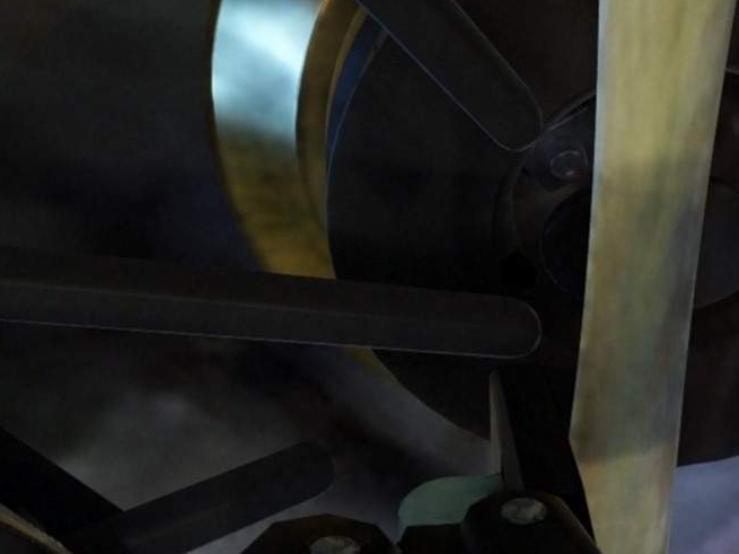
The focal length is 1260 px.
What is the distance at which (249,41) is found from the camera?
0.227 metres

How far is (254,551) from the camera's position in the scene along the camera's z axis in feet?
0.380

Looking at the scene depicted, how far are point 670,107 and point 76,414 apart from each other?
0.179 metres

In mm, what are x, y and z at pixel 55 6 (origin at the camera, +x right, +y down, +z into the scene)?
(-56, -48, 228)

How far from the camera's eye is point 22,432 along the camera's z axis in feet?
0.949

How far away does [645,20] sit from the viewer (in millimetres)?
143

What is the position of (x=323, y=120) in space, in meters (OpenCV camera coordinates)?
(-0.008, -0.028, 0.228)

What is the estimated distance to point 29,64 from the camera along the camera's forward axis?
0.235 meters

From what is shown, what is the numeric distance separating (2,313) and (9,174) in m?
0.083

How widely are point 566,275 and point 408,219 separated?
0.094ft

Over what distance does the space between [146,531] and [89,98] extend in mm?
85

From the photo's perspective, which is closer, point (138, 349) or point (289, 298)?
point (289, 298)

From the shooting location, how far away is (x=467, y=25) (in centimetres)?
15.0

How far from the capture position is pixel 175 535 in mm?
198

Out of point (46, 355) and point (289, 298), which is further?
point (46, 355)

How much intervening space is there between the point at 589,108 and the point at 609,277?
1.79 inches

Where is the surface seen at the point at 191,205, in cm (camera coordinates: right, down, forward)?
(-3.5, -1.4, 25.2)

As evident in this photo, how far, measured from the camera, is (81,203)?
252 mm

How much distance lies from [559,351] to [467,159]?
1.70 inches

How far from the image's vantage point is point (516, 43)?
0.618ft
